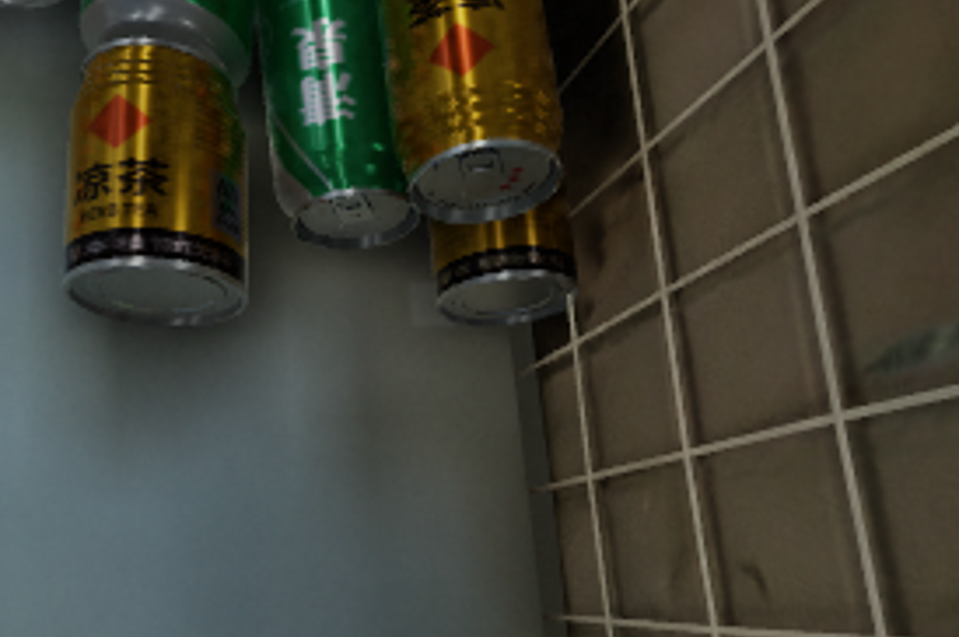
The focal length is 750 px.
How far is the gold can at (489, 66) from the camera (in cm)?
27.7
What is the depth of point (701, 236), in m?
0.281
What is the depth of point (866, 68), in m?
0.217
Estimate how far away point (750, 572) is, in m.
0.259
